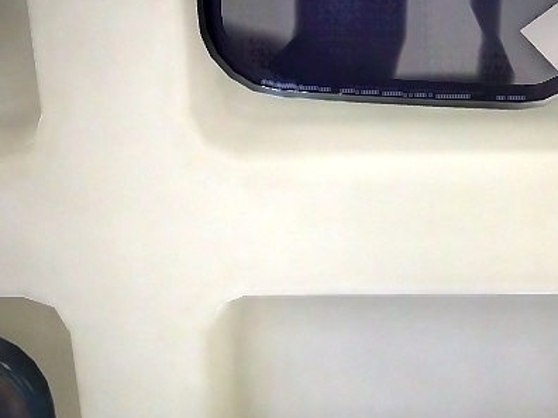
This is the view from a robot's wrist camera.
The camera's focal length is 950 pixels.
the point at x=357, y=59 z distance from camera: 110 mm
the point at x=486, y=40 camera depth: 108 mm
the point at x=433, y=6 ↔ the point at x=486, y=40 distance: 7 mm
